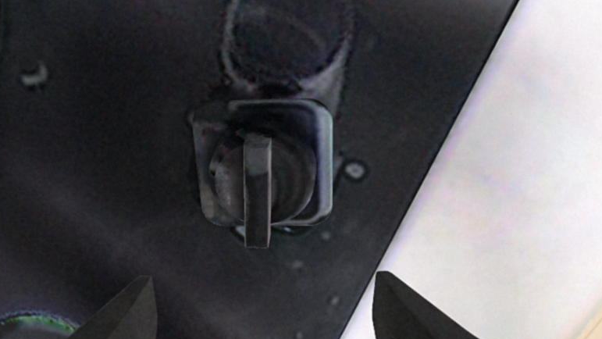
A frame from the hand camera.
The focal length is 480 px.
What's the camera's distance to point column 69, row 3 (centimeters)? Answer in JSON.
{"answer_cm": 15.7}
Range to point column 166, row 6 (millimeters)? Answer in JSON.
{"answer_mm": 157}
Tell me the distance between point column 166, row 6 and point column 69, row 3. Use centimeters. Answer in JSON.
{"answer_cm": 3.5}
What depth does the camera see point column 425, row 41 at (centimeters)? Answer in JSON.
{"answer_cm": 16.0}
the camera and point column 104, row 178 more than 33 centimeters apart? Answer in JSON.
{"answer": false}
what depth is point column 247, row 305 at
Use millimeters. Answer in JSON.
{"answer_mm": 210}
